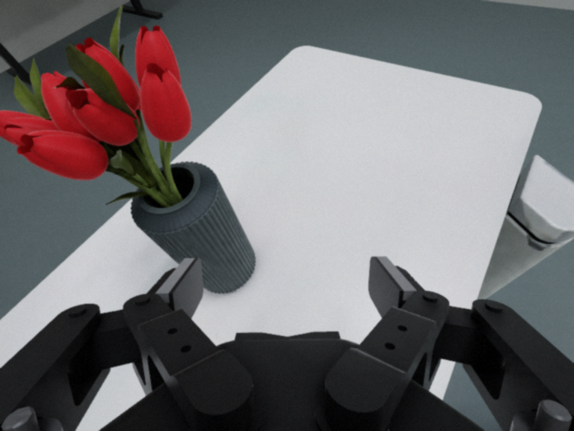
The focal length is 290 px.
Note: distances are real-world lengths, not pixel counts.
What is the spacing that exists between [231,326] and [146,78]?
32.7 centimetres

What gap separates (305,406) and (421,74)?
0.765 meters

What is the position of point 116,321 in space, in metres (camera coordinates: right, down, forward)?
(-0.058, 0.036, 0.098)

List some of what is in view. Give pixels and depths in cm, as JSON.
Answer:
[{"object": "red flowers", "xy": [93, 126], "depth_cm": 19.0}]

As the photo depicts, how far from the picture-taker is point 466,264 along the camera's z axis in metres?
0.408

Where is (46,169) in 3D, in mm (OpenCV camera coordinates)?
(-162, -31, 194)

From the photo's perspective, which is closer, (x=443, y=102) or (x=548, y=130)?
(x=443, y=102)

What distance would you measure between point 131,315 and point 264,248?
0.372 m

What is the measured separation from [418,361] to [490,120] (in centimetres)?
64.1

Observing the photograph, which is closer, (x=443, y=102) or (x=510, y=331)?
(x=510, y=331)

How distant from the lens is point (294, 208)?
500mm

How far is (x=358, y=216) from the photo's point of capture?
474mm

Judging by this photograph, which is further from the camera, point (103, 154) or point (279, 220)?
point (279, 220)

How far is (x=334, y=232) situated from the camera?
46.4 cm

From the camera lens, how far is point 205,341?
0.073 metres

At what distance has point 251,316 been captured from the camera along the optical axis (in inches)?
16.02

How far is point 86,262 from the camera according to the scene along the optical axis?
1.617 ft

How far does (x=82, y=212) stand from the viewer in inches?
62.41
